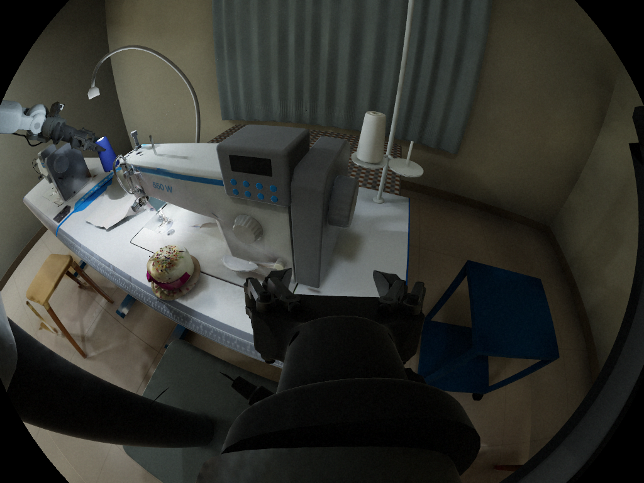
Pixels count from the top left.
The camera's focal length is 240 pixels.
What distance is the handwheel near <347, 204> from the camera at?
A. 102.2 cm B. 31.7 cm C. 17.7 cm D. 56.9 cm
B. 31.7 cm
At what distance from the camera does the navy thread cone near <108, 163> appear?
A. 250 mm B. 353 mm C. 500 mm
C. 500 mm
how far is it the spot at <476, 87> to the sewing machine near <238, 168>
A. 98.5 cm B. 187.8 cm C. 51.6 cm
B. 187.8 cm
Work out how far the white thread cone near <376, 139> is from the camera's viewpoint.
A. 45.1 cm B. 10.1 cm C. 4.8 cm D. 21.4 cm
A. 45.1 cm
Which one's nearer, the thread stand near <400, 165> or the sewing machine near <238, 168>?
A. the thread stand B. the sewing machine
B. the sewing machine
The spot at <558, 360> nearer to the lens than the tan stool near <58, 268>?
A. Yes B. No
B. No
